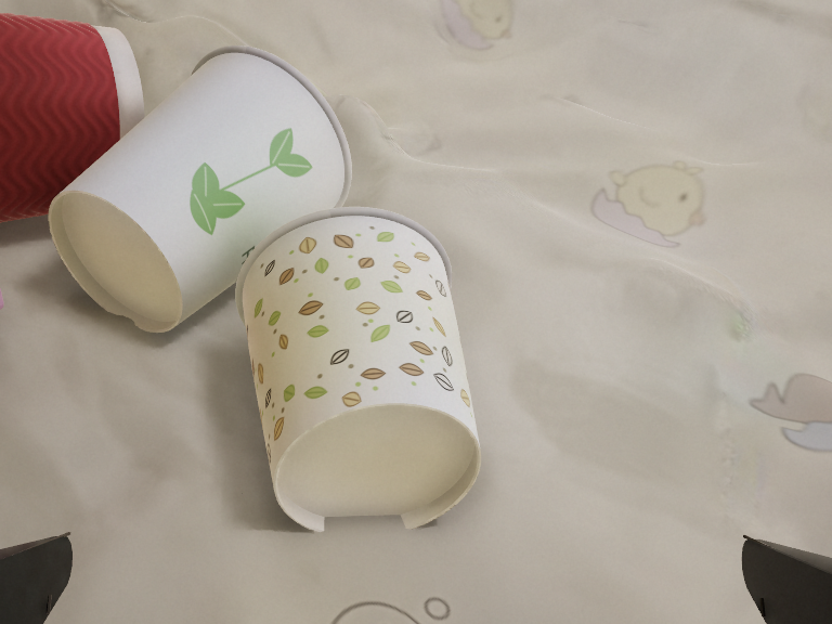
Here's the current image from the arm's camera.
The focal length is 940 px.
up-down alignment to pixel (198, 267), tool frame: Up by 3.7 centimeters
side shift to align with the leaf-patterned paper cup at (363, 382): Left by 1.1 centimeters
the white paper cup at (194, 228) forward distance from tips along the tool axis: 12.7 centimeters
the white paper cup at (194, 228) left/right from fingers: Left by 6.4 centimeters
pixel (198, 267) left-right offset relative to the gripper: Left by 6.4 centimeters
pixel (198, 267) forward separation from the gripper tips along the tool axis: 12.9 centimeters
